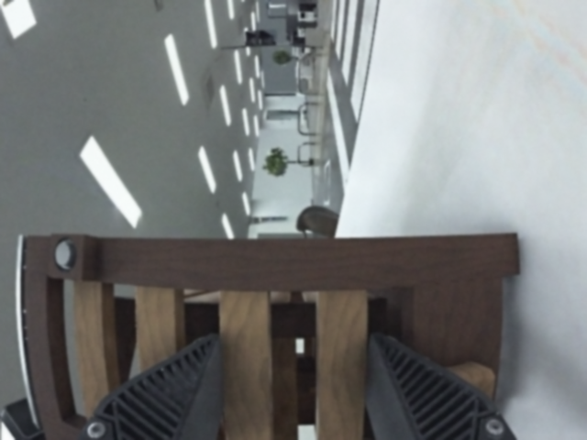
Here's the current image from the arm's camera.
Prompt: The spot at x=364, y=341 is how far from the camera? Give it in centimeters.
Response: About 8.6 cm from the camera.

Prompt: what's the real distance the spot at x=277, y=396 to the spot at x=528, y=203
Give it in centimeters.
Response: Roughly 12.9 cm in a straight line.

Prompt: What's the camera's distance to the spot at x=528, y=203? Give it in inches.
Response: It's about 3.4 in away.

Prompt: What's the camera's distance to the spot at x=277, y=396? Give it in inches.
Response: Roughly 4.1 in.

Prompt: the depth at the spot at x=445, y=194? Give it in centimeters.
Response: Roughly 15.8 cm from the viewpoint.

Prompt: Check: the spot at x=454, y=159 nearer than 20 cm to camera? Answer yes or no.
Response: Yes.

